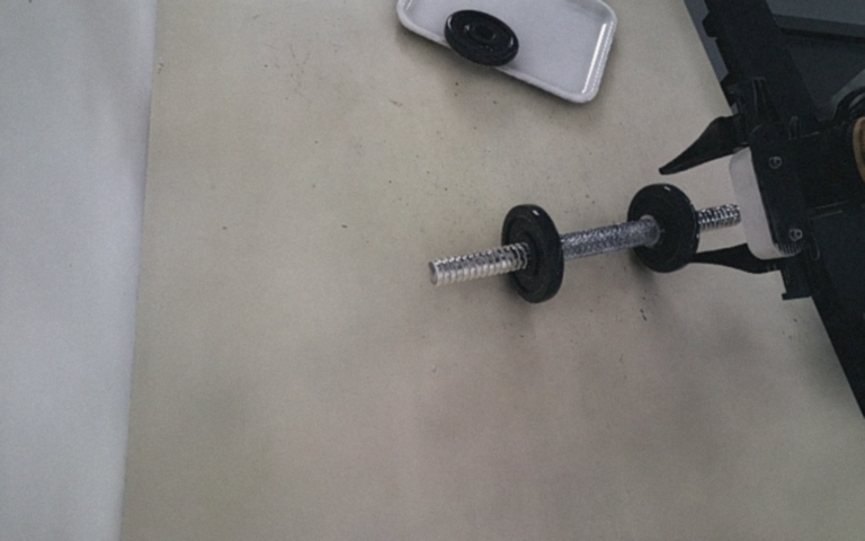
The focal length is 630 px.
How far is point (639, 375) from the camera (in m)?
0.615
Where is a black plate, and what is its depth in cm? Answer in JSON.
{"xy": [498, 52], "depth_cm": 73.0}
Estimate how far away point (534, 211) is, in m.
0.561
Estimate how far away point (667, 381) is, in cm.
61.9
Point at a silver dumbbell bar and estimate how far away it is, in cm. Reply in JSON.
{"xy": [583, 245], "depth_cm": 59.7}
